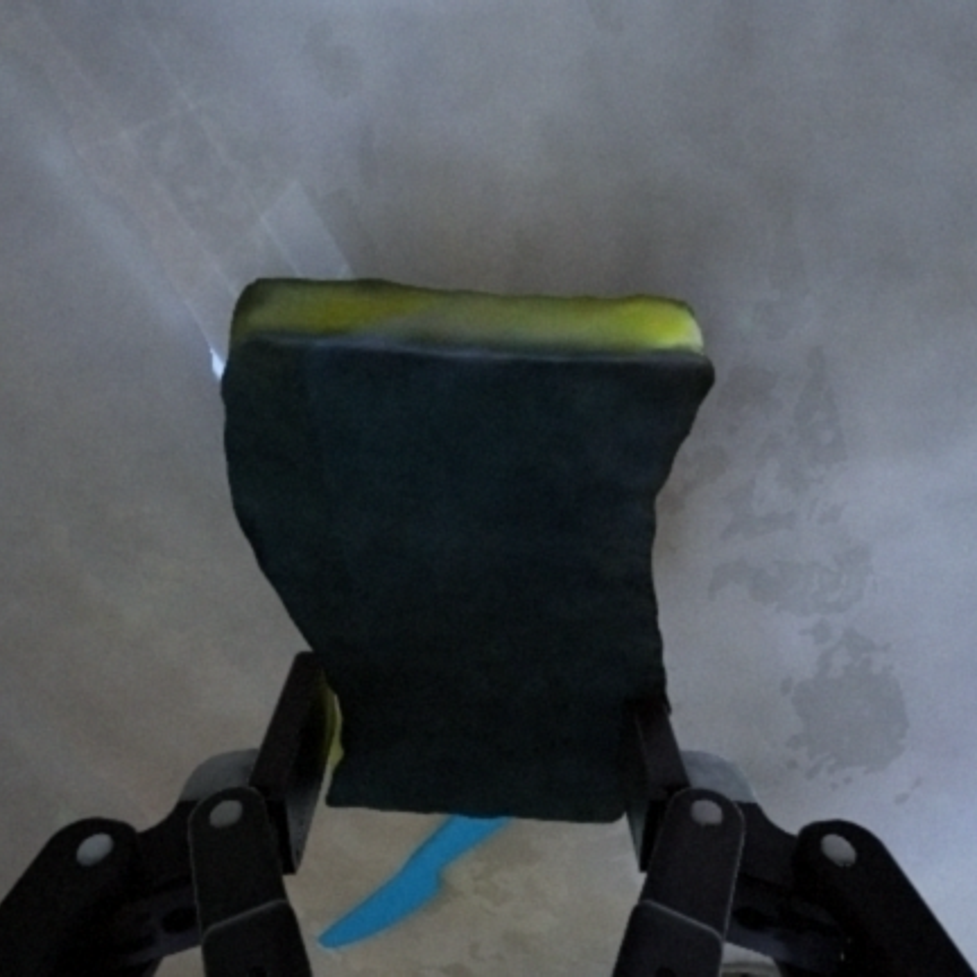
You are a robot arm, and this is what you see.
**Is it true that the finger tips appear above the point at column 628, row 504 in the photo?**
no

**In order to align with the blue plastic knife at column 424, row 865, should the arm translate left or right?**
left

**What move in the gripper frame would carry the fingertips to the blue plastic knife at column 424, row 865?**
left 2.1 cm, down 15.7 cm and forward 6.4 cm

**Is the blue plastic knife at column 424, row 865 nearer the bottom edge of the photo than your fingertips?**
yes

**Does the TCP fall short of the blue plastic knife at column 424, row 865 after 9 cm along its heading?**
no

